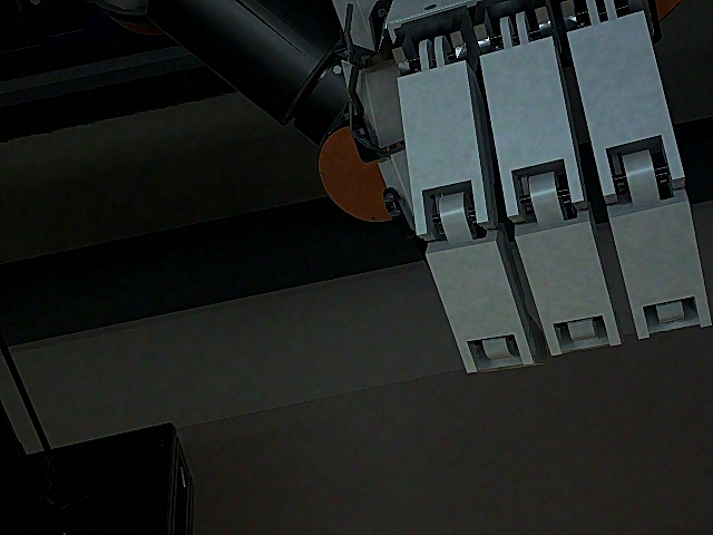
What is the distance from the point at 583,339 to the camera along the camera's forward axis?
1.199 ft

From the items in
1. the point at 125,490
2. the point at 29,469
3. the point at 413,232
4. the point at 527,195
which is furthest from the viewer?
the point at 125,490

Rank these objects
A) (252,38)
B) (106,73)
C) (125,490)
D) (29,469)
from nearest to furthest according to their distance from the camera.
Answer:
(252,38) < (29,469) < (125,490) < (106,73)

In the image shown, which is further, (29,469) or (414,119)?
(29,469)

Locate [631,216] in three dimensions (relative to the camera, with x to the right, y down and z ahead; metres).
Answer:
(0.093, -0.017, 0.321)

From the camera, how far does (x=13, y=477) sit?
131.8cm

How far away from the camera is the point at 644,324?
34.8 centimetres

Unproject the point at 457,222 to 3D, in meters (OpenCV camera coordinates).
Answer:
(0.036, -0.016, 0.336)

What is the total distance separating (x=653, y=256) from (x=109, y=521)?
117.4 cm

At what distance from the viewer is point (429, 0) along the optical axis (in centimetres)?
37.5

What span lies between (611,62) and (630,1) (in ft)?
0.080

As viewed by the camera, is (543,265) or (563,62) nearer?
(543,265)

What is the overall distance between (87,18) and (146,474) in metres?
0.762

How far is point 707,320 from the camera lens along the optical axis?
0.343m

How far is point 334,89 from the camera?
0.744 meters

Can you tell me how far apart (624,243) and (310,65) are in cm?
45.6

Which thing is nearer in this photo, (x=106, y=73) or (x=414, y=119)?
(x=414, y=119)

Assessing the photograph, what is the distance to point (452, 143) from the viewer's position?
0.337 metres

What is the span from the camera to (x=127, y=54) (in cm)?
214.9

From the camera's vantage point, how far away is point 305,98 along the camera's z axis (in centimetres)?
77.0

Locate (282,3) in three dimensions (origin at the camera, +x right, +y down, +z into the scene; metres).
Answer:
(-0.058, -0.207, 0.740)

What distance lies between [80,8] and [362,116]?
50.4 centimetres
